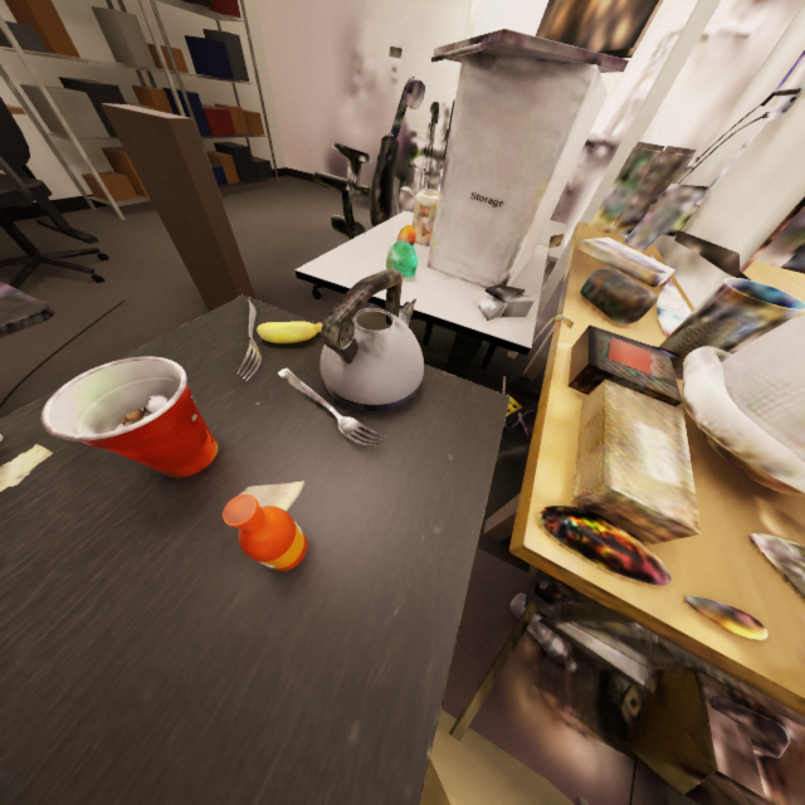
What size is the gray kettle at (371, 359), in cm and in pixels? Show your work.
Physical size ≈ 14.7 cm
Opposite edges: (361, 279), (378, 411)
Size in the image = √((378 − 361)² + (411 − 279)²) = 133 px
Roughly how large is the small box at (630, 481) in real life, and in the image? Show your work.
Physical size ≈ 16.7 cm
Opposite edges: (616, 383), (639, 538)
Size in the image = √((639 − 616)² + (538 − 383)²) = 157 px
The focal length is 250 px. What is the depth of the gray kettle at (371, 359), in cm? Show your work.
Distance = focal length × physical size / size in the image = 250 × 14.7 / 133 = 27.6 cm
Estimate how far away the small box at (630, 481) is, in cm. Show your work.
Distance = focal length × physical size / size in the image = 250 × 16.7 / 157 = 26.6 cm
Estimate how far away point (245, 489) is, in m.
0.248
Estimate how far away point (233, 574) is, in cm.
20.6
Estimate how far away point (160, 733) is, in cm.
15.3
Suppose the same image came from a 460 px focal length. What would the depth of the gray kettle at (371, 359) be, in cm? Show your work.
Distance = focal length × physical size / size in the image = 460 × 14.7 / 133 = 50.8 cm
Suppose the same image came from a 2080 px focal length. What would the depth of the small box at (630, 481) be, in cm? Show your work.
Distance = focal length × physical size / size in the image = 2080 × 16.7 / 157 = 221.2 cm
